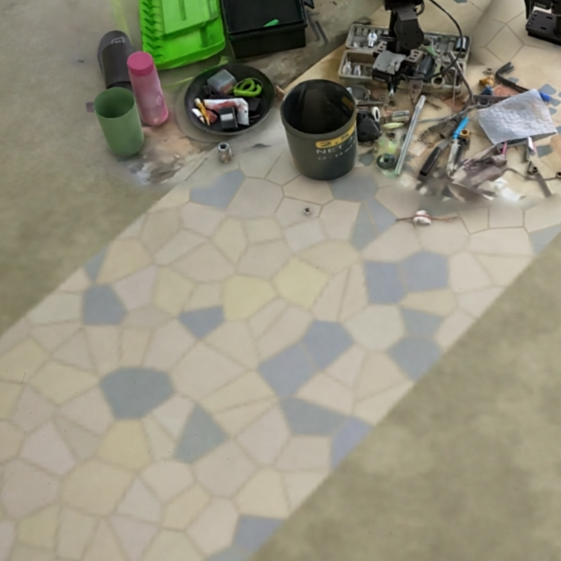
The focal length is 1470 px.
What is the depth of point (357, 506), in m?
2.854
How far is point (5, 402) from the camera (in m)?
3.023
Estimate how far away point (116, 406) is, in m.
3.010
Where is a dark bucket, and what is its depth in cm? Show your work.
Pixel: (310, 131)
Endpoints: (317, 79), (321, 180)
Size in the image = sqrt((321 - 317)^2 + (180 - 79)^2) = 101 px
True size: about 22.9 cm
Distance from the camera = focal length * true size / size in the image = 1470 * 22.9 / 101 = 333.3 cm
